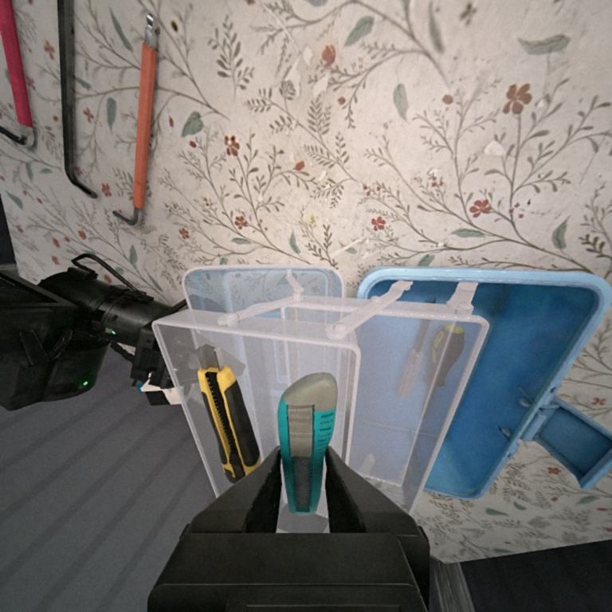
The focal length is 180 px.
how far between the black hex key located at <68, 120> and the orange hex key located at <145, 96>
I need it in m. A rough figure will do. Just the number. 0.13
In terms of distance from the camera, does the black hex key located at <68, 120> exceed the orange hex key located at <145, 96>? Yes.
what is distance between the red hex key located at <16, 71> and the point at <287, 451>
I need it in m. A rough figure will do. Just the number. 0.51
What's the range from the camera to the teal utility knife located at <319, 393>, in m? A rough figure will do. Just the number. 0.09
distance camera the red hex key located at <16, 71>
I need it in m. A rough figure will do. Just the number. 0.21
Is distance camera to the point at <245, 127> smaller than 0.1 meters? No.
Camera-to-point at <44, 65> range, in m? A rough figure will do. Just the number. 0.21
